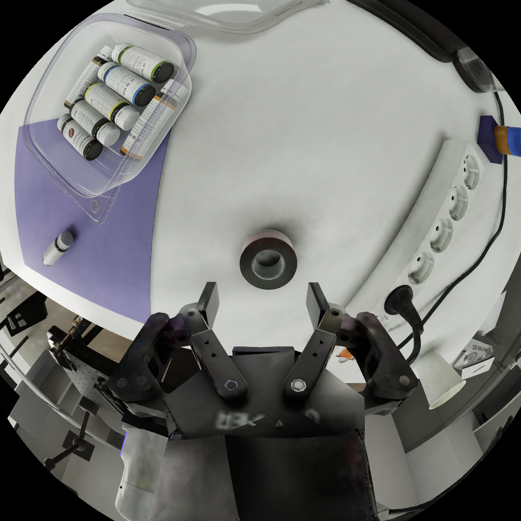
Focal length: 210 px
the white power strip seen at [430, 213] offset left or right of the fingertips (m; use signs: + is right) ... +0.167
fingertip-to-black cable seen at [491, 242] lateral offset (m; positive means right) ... +0.385
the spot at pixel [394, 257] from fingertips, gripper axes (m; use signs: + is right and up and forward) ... +0.141, +0.015, +0.029
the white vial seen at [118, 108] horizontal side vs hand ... left
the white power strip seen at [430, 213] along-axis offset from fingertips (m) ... 0.015
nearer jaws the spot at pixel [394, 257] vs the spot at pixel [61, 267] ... spot at pixel [394, 257]
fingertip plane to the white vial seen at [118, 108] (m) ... 0.016
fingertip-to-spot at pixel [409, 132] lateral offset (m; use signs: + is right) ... +0.153
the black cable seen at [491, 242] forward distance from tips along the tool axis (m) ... 0.038
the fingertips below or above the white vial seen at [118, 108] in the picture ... below
